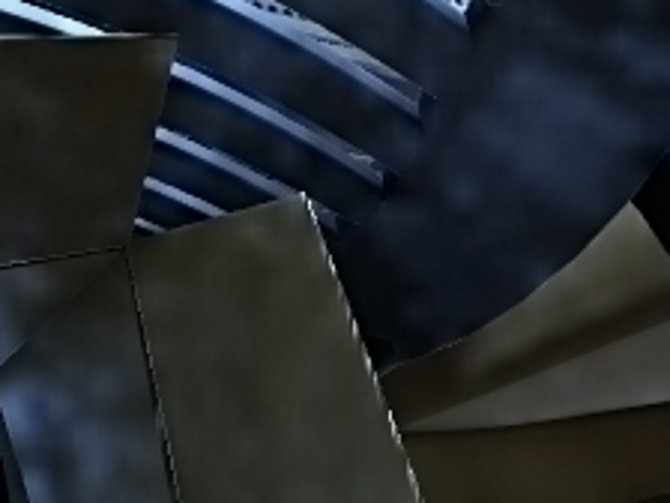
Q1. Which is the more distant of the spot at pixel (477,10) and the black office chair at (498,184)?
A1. The black office chair at (498,184)

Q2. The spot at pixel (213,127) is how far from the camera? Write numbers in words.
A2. Two hundred five millimetres

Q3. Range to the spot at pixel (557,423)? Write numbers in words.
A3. Five hundred thirty-six millimetres

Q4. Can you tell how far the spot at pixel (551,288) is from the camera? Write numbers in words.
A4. Three hundred forty-five millimetres

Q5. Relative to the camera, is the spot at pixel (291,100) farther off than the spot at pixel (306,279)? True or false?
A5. True

